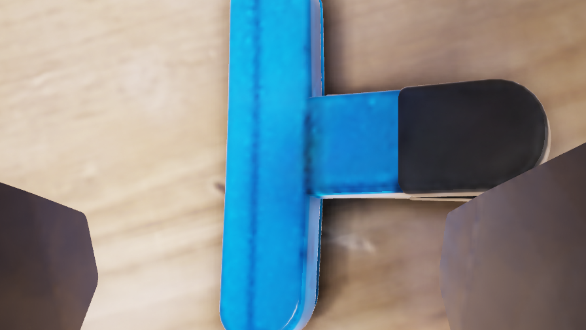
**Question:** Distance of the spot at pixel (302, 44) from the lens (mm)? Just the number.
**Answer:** 142

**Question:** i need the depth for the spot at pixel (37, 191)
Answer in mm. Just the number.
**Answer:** 155

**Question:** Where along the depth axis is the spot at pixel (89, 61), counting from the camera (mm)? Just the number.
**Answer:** 159

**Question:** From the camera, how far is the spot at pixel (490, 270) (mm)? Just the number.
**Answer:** 70

